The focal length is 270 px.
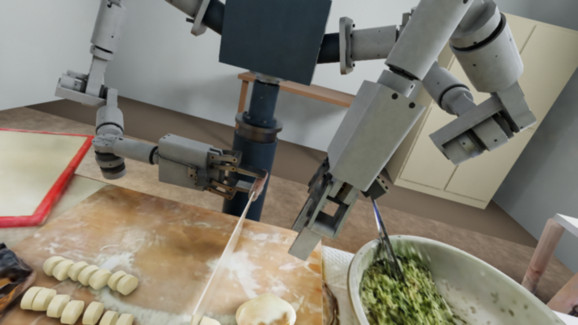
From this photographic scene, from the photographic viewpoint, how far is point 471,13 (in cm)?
28.8

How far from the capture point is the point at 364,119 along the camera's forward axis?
0.235 meters

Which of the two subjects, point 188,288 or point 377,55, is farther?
point 377,55

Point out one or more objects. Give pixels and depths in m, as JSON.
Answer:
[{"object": "cleaver", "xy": [257, 182], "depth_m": 0.506}, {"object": "dough slice", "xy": [74, 307], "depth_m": 0.323}]

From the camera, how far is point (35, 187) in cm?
53.7

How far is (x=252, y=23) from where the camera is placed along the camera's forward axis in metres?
0.711

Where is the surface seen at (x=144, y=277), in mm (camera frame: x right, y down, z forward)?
(-221, 176, 405)

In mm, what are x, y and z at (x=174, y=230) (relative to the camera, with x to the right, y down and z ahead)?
(-219, 130, 506)

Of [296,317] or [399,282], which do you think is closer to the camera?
[296,317]

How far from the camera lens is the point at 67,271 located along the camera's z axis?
373 millimetres

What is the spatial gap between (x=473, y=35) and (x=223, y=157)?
0.413m

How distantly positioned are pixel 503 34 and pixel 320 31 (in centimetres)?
47.7

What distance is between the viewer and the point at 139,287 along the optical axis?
0.389m

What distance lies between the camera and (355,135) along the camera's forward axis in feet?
0.791

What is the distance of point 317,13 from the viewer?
0.682 m

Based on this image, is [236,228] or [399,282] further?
[399,282]

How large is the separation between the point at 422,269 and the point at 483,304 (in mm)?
113

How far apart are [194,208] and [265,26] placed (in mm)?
503
